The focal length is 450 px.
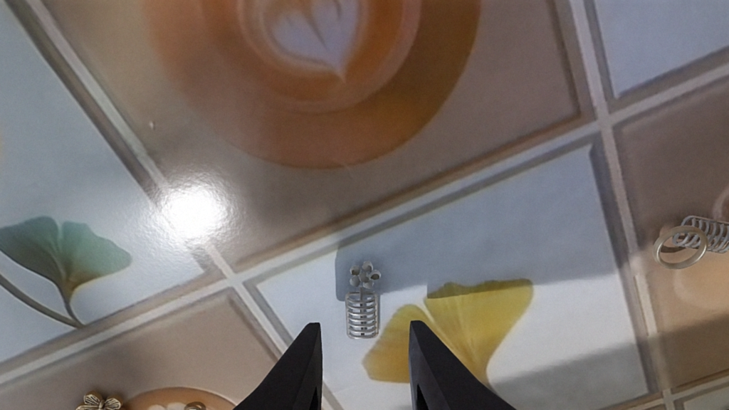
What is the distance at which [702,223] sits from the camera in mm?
115

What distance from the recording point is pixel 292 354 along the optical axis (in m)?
0.089

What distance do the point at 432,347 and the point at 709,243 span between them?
82mm

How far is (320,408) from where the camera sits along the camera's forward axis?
0.341ft

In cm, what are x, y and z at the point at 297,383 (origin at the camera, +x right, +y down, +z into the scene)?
(-1.2, 3.1, 7.7)

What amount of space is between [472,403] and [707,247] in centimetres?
9.1

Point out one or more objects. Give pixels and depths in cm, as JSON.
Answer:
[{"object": "small gold ring", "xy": [698, 231], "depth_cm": 11.3}, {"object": "silver hair clip", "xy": [367, 281], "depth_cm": 12.0}]

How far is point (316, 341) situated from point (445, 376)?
3.1 cm

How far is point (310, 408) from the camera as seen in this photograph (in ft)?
0.322

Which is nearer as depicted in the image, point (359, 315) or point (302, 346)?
point (302, 346)

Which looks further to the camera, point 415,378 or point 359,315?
point 359,315

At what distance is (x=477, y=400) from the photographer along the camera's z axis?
0.071 m

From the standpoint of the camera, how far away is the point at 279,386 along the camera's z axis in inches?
2.99

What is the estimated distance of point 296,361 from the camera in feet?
0.282

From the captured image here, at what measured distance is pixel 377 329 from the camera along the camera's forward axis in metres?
0.128

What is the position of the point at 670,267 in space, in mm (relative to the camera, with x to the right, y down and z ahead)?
(81, 16, 119)

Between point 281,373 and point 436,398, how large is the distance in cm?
2.8

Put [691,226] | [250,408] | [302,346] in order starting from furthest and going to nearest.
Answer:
[691,226], [302,346], [250,408]
